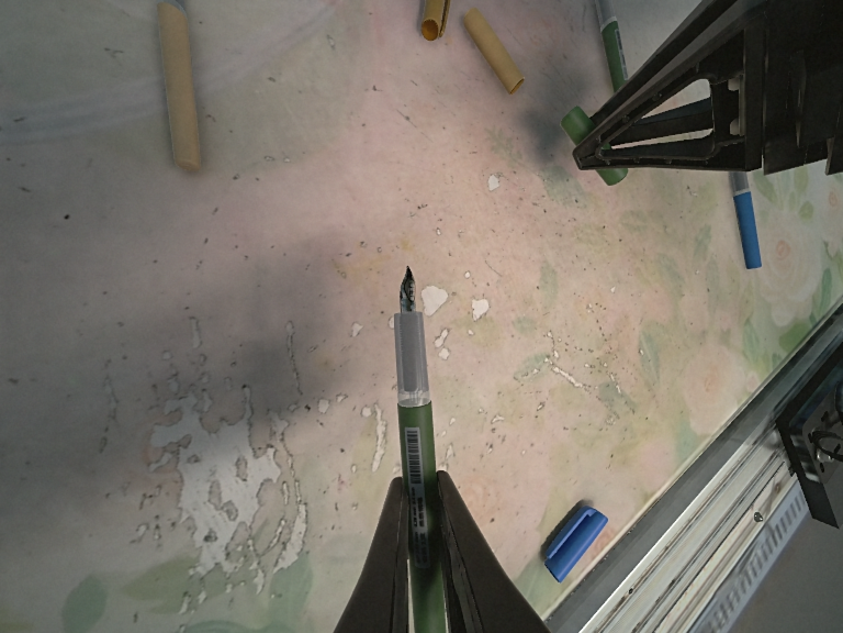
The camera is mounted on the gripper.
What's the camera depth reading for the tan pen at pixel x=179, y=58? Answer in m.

roughly 0.128 meters

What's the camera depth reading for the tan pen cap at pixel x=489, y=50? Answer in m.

roughly 0.181 meters

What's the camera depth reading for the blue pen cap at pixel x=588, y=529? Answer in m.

roughly 0.186 meters

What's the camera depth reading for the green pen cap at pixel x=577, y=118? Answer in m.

roughly 0.153 meters

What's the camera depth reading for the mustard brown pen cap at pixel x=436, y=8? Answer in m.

roughly 0.166 meters

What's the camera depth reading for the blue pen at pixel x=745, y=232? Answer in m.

roughly 0.265 meters

